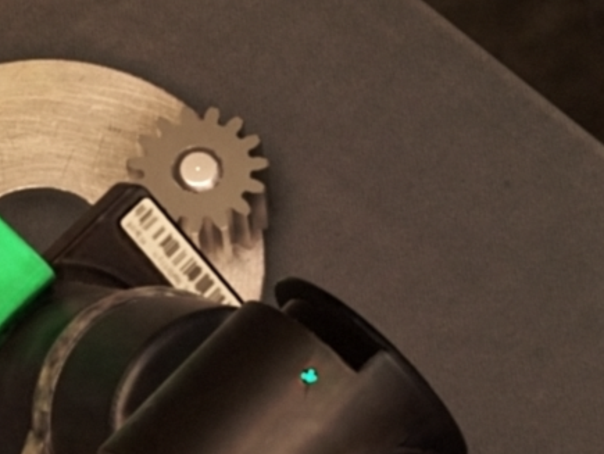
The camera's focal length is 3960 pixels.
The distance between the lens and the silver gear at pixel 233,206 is 46.0 inches.
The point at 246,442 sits 34.4 inches from the camera.
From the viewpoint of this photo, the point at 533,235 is 47.1 inches away.
